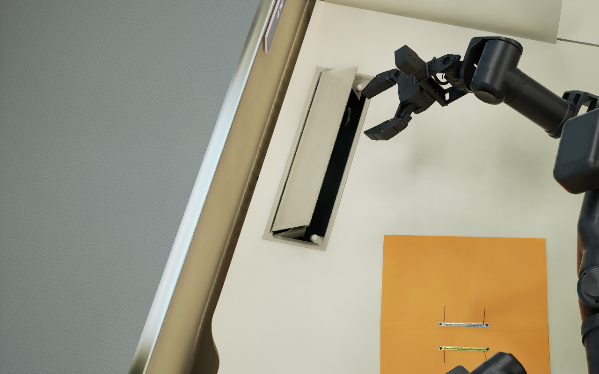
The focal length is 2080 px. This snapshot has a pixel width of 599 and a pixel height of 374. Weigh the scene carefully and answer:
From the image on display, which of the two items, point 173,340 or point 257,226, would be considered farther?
point 257,226

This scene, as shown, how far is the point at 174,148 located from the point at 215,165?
136.6 cm

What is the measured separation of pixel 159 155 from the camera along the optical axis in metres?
5.517

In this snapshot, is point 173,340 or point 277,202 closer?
point 173,340

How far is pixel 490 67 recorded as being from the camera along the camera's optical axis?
4222 millimetres

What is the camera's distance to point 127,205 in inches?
213.11

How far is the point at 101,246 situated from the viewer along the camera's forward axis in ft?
17.493

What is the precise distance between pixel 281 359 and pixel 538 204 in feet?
2.213

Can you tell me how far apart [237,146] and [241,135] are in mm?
31

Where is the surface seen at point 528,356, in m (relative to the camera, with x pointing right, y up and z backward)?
(0.464, -0.342, -4.204)

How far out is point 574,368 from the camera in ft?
13.731

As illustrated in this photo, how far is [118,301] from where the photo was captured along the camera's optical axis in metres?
5.224

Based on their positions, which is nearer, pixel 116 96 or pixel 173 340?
pixel 173 340

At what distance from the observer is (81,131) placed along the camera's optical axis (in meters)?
5.575

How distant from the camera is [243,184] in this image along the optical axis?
447.9 cm

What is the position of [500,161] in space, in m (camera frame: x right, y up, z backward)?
(0.437, 0.056, -4.523)

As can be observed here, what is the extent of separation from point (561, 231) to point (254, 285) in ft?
2.174
